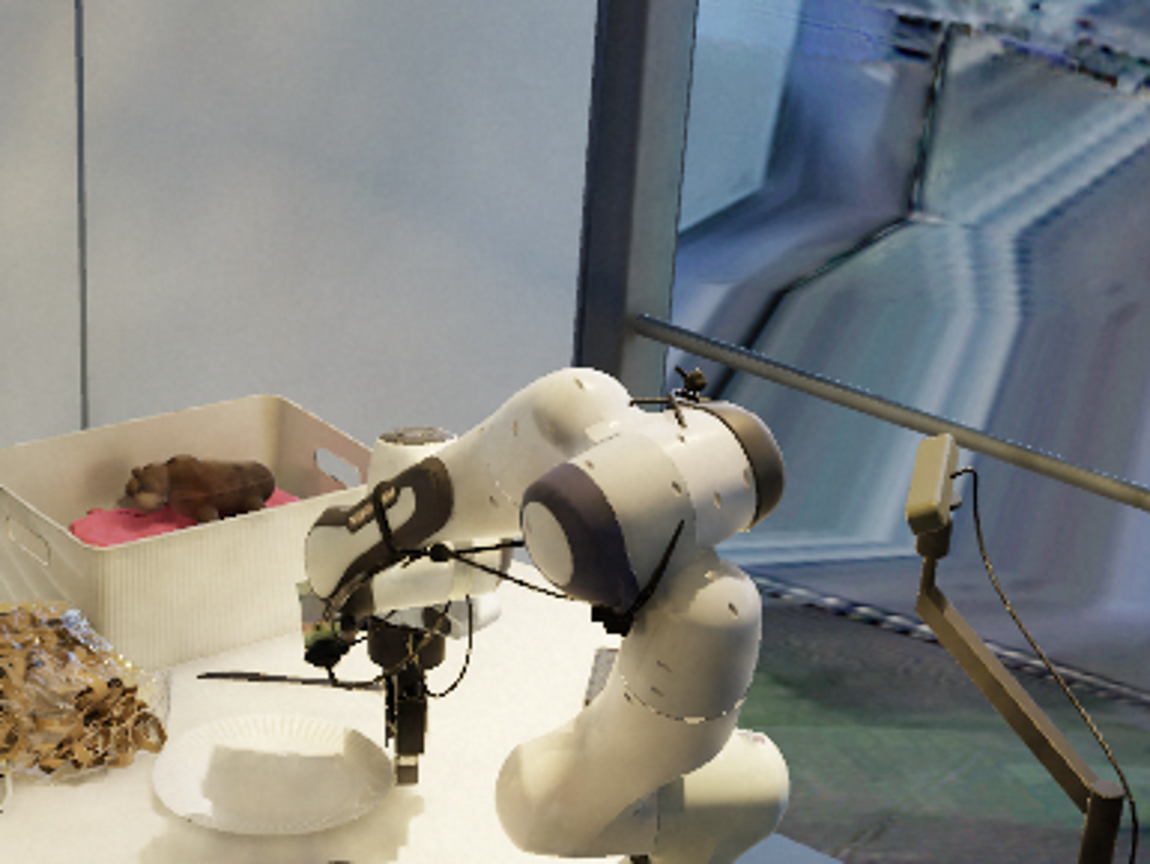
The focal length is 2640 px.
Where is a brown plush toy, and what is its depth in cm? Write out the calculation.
Position in the image: (165, 485)
Opposite edges: (128, 484), (271, 497)
Apparent size = √((271 - 128)² + (497 - 484)²) = 144 px
True size ≈ 15.2 cm
Depth = focal length · true size / apparent size = 2640 · 15.2 / 144 = 278.7 cm
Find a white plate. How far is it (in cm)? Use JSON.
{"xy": [339, 760], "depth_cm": 260.8}
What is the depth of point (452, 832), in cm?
252.6
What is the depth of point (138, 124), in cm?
316.2
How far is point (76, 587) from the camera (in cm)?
264.4
